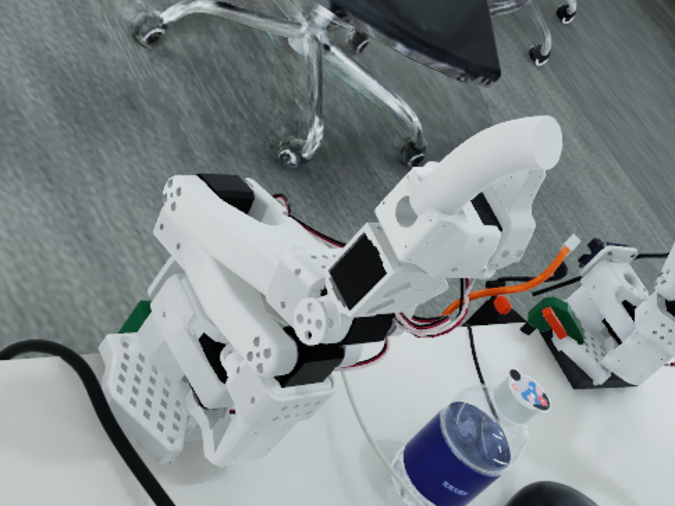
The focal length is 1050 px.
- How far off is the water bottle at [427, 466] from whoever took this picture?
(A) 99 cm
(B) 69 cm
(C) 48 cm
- B
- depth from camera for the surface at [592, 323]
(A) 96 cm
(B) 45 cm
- A
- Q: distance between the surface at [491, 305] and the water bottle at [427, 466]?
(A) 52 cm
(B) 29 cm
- B
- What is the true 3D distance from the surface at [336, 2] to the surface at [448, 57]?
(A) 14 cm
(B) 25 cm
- B
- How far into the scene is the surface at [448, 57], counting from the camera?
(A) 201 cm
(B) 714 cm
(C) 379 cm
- A
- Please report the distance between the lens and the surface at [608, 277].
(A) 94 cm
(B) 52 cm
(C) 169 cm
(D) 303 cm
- A
